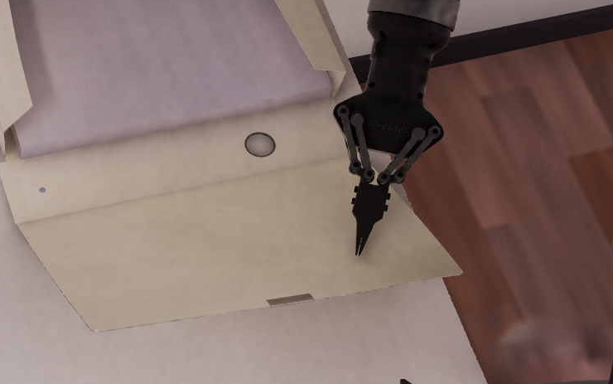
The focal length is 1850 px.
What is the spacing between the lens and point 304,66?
173.9 centimetres

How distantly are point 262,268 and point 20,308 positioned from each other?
21.9 cm

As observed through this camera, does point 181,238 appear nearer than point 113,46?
Yes

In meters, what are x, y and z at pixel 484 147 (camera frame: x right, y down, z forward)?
(0.258, -0.065, 2.688)

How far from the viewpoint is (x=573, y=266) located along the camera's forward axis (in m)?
2.60

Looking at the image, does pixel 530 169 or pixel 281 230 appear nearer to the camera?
pixel 281 230

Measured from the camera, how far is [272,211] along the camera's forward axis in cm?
162.4

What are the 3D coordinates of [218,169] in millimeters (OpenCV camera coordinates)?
(-80, -20, 1683)

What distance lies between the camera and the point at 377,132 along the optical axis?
152.8 centimetres

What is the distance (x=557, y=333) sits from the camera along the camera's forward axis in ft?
8.34

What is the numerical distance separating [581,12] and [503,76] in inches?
6.13

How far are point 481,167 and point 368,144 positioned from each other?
1.16 meters

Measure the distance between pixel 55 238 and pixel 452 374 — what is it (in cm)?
36.4

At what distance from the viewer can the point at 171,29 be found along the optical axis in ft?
5.71

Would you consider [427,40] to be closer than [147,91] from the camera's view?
Yes

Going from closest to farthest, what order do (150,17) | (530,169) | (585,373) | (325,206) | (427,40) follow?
(427,40) → (325,206) → (150,17) → (585,373) → (530,169)

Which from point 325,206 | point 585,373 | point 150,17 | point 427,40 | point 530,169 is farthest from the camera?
point 530,169

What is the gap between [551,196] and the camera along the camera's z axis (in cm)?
266.0

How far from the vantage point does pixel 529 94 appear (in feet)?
9.02

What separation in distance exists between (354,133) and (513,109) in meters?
1.24

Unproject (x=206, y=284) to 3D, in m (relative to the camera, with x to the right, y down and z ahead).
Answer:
(-0.081, 0.075, 1.499)

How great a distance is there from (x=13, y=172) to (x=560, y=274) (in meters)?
1.13

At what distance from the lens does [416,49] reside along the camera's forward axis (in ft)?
4.99
